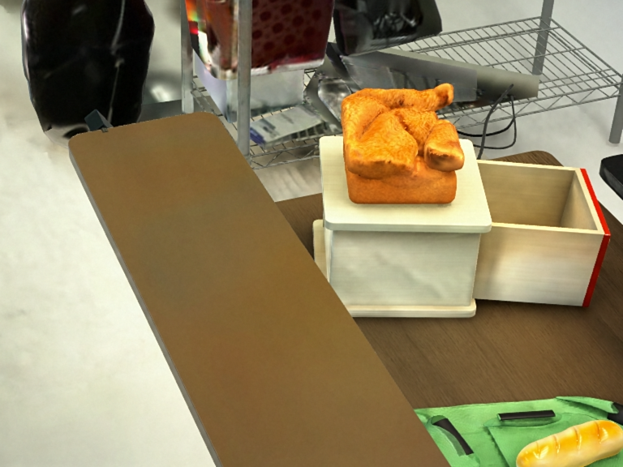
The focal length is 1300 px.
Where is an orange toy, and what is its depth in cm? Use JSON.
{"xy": [405, 159], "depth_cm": 115.4}
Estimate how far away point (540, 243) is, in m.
1.20
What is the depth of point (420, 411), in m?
1.12
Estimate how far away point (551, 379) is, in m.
1.17
